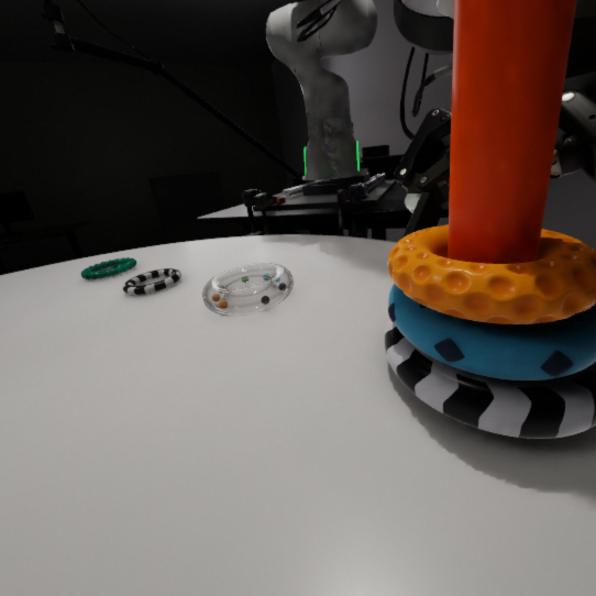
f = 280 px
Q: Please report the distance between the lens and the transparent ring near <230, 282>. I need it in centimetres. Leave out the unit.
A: 28.8
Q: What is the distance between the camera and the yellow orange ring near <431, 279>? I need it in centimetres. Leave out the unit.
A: 10.8
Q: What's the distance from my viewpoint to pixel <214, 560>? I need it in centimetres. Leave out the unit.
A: 11.2
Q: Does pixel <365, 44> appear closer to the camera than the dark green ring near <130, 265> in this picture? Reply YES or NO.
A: NO.
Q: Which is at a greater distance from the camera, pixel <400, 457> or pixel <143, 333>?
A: pixel <143, 333>
